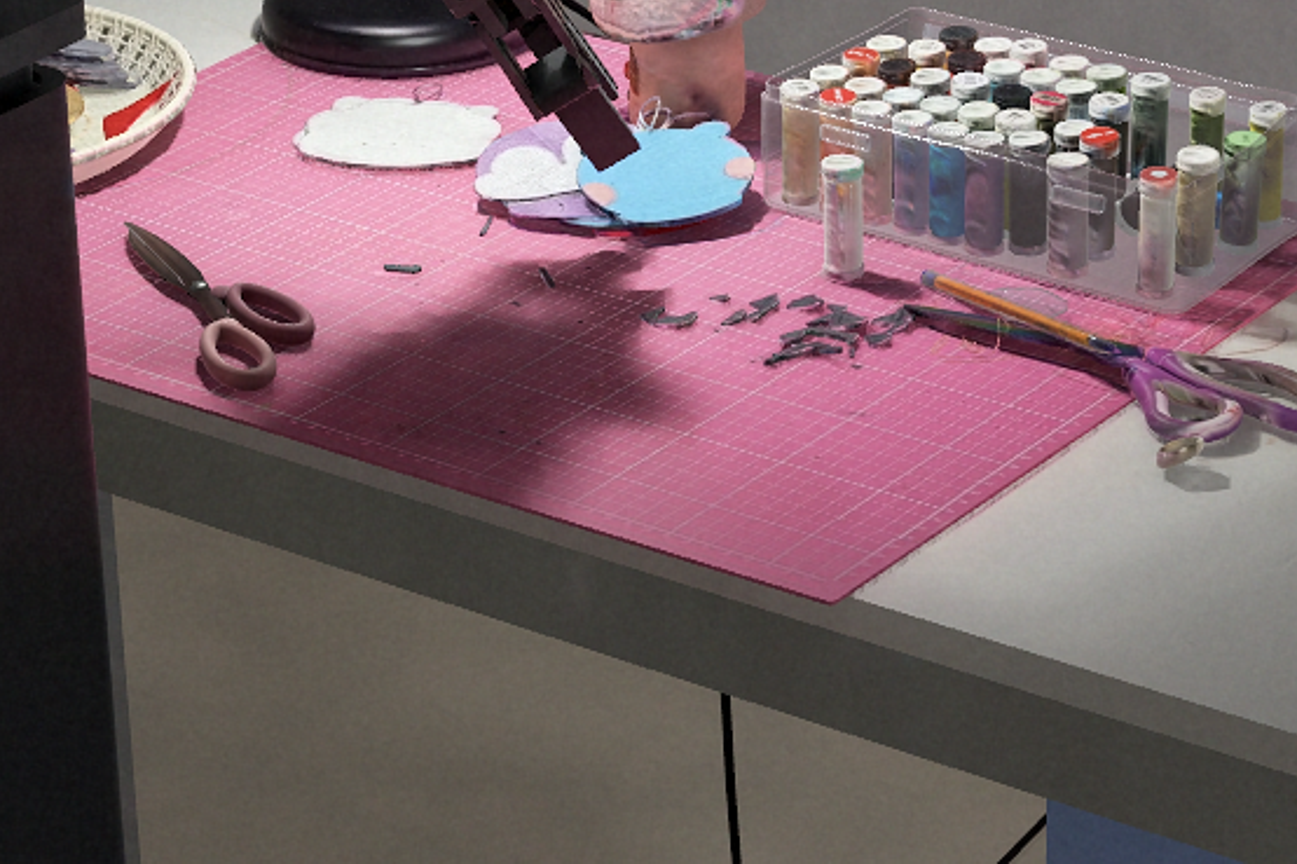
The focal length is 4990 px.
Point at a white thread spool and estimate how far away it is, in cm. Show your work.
Pixel: (846, 256)
Edge pixels: (842, 155), (842, 280)
Size in pixels = 280 - 155 = 125 px
Actual size ≈ 5.8 cm
Depth = focal length · actual size / size in pixels = 4990 · 5.8 / 125 = 231.5 cm
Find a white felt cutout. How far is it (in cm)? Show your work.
Pixel: (345, 134)
Edge pixels: (304, 126), (501, 126)
Size in pixels = 501 - 304 = 197 px
Actual size ≈ 9.7 cm
Depth = focal length · actual size / size in pixels = 4990 · 9.7 / 197 = 245.7 cm
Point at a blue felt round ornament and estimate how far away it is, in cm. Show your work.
Pixel: (698, 174)
Edge pixels: (580, 189), (755, 164)
Size in pixels = √((755 - 580)² + (189 - 164)²) = 177 px
Actual size ≈ 8.4 cm
Depth = focal length · actual size / size in pixels = 4990 · 8.4 / 177 = 236.8 cm
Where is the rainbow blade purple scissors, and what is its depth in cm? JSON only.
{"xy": [1185, 371], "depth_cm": 216.3}
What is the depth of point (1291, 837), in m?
2.37
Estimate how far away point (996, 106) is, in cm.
231.1
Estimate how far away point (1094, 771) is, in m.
2.42
